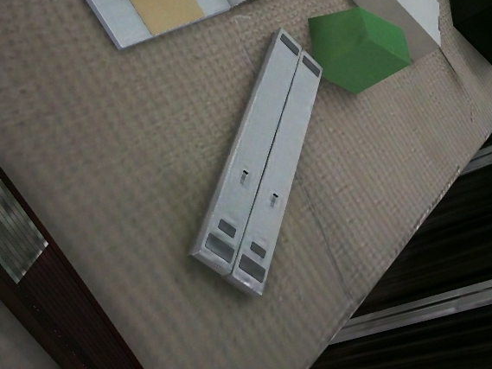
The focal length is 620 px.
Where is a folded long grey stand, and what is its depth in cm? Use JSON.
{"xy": [274, 111], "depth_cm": 51.8}
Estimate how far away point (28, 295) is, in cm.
31.0
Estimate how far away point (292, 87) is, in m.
0.550
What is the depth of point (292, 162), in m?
0.509
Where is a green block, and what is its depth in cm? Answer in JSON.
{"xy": [353, 36], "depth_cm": 59.0}
